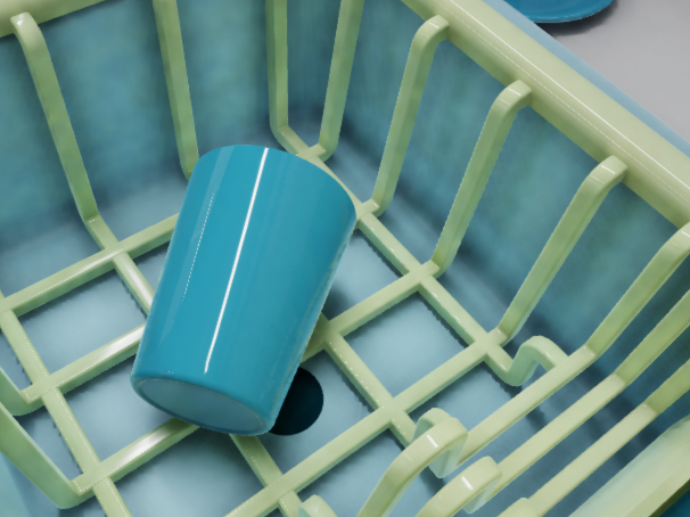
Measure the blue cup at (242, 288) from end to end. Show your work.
Real size ≈ 6.2 cm
Edges: (197, 425), (288, 152)
Size in pixels = sqrt((288 - 197)^2 + (425 - 152)^2) = 288 px
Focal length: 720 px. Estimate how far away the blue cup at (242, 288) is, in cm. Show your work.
Distance from the camera = focal length * real size / size in pixels = 720 * 6.2 / 288 = 15.5 cm
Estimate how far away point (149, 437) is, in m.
0.16
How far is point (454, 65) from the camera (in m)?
0.17
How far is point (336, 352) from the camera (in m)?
0.17
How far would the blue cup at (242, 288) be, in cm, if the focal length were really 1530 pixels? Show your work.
Distance from the camera = focal length * real size / size in pixels = 1530 * 6.2 / 288 = 32.9 cm
